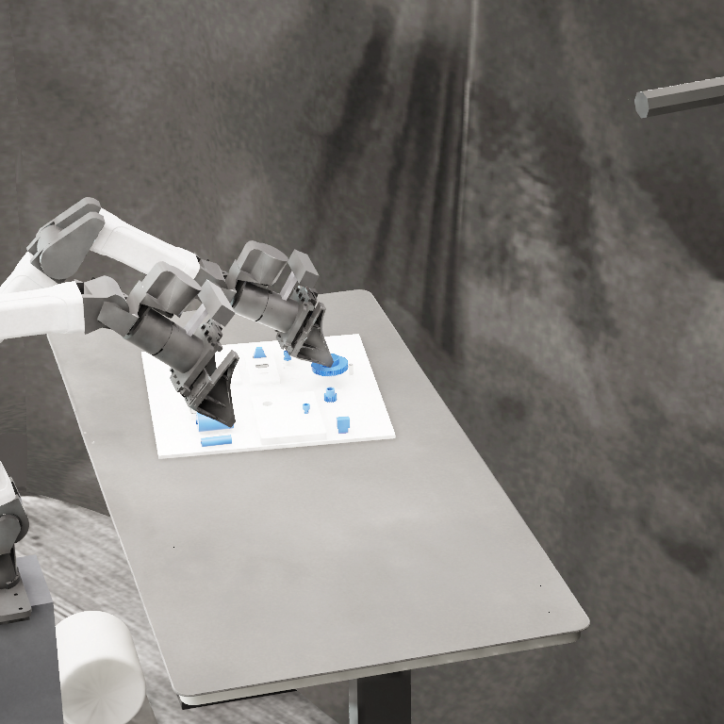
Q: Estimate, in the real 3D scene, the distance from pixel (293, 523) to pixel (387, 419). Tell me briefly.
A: Close to 0.4 metres.
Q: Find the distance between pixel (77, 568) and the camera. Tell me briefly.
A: It's roughly 4.9 metres from the lens.
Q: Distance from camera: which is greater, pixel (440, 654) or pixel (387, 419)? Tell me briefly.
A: Pixel (387, 419) is further away.
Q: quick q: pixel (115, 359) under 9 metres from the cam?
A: yes
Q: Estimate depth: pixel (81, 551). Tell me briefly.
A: It's about 4.9 metres away.
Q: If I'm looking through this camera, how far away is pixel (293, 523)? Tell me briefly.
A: Approximately 3.6 metres.
